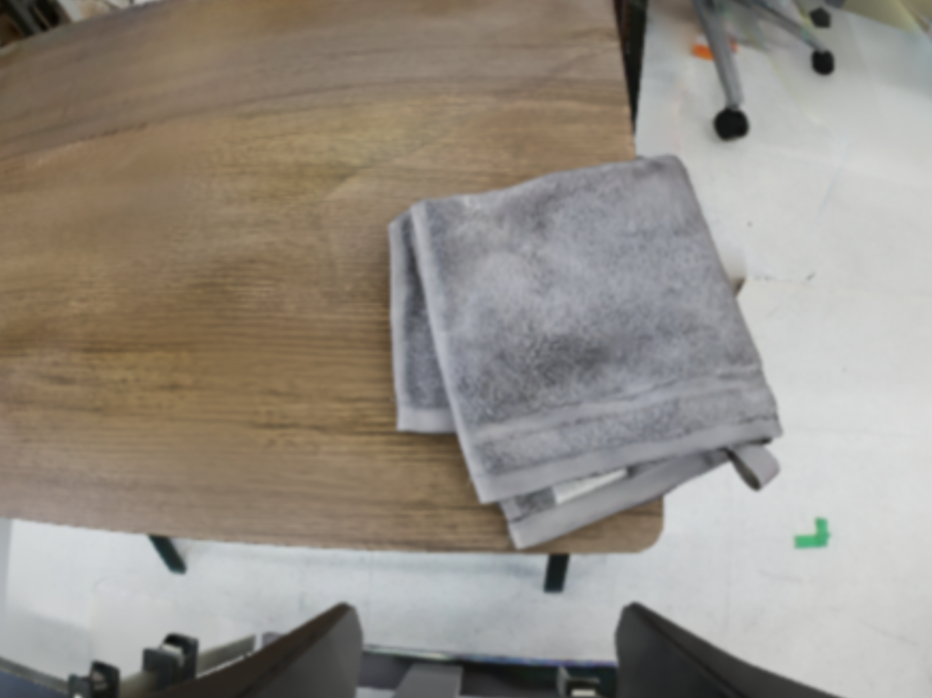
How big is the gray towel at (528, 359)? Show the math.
True size ≈ 19.0 cm
Endpoints: (394, 392), (739, 308)
Size in the image = √((739 - 394)² + (392 - 308)²) = 355 px
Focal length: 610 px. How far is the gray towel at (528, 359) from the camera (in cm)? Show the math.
Distance from the camera = focal length × true size / size in the image = 610 × 19.0 / 355 = 32.6 cm
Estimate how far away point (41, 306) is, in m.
0.337
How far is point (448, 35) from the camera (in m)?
0.380
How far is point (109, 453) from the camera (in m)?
0.314
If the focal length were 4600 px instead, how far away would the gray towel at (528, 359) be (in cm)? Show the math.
Distance from the camera = focal length × true size / size in the image = 4600 × 19.0 / 355 = 246.2 cm
